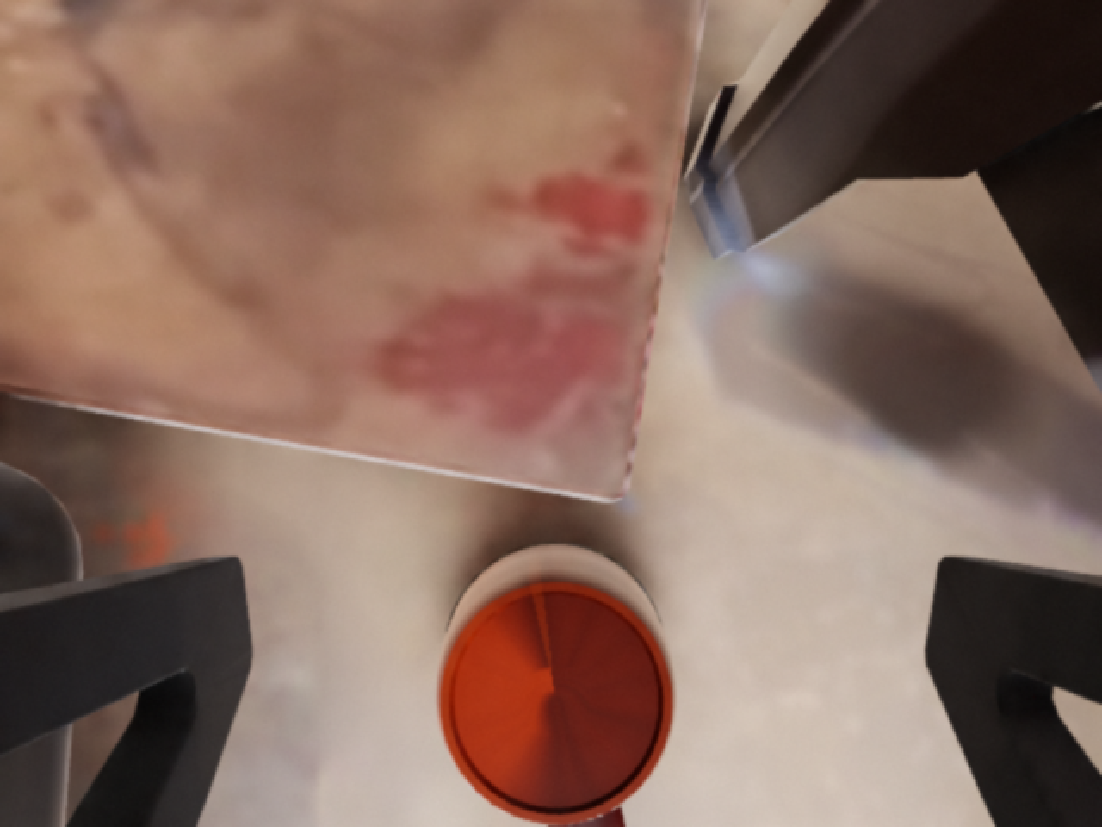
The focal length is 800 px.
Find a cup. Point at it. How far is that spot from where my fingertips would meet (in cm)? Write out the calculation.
Where the fingertips would meet: at (589, 606), depth ≈ 9.5 cm
Cup: at (532, 703), depth ≈ 17.0 cm
Ahead = object depth − fingertip depth = 17.0 − 9.5 = 7.5 cm
Right of the fingertips ≈ -0.8 cm
Down from the fingertips ≈ 3.8 cm
Distance = √(ahead² + right² + down²) = √(7.5² + (-0.8)² + 3.8²) = 8.4 cm
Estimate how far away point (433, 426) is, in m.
0.174
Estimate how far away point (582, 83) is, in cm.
18.4
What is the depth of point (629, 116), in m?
0.183
